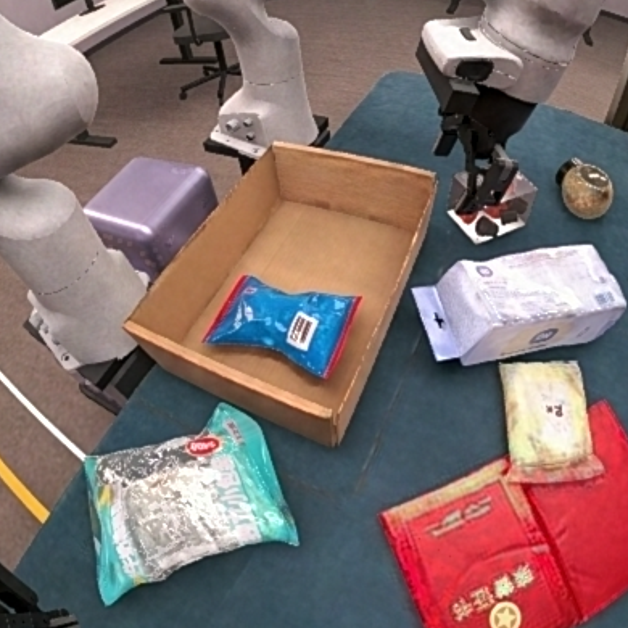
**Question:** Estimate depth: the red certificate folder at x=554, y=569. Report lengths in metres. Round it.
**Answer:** 0.35

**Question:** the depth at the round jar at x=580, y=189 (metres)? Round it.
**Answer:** 0.59

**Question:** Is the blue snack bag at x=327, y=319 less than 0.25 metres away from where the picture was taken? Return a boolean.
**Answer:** False

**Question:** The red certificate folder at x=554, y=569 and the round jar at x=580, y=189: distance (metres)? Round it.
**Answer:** 0.56

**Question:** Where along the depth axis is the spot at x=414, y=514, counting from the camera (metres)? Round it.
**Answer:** 0.41

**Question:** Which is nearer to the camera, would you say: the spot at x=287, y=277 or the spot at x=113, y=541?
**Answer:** spot at x=113, y=541

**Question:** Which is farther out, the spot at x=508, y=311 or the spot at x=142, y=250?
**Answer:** spot at x=142, y=250

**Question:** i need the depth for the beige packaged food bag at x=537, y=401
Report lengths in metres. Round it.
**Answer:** 0.44

